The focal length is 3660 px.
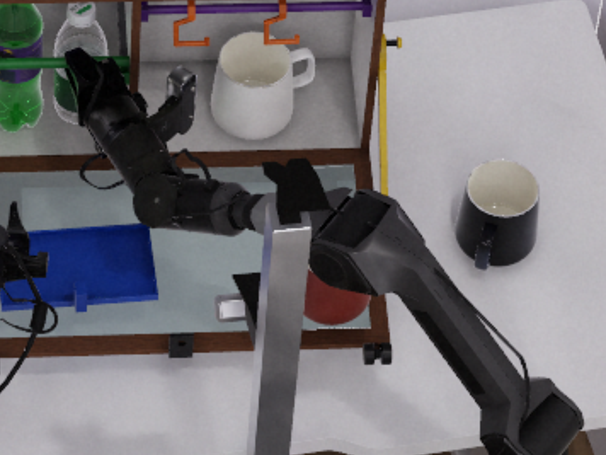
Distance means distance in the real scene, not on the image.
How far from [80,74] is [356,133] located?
35.9 cm

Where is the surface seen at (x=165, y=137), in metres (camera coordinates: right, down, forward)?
(-0.149, -0.098, 3.982)

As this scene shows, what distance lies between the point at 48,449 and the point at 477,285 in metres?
0.530

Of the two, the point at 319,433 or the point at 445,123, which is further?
the point at 445,123

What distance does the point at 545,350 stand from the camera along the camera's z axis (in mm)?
4084

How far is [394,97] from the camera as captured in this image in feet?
14.080

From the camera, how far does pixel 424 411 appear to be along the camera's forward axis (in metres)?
4.024

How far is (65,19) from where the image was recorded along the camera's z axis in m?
4.155

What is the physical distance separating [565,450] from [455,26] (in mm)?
724

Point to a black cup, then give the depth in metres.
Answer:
[506, 198], 4.187 metres

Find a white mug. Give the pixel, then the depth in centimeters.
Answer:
[252, 69], 420.0 centimeters

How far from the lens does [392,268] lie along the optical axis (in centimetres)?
370.8

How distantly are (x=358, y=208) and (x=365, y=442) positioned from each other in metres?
0.357

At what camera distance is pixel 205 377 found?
13.237 feet

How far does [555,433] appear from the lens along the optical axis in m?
3.778

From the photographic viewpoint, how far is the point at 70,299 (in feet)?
13.153

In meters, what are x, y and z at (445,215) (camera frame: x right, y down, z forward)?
(0.163, -0.014, 4.191)
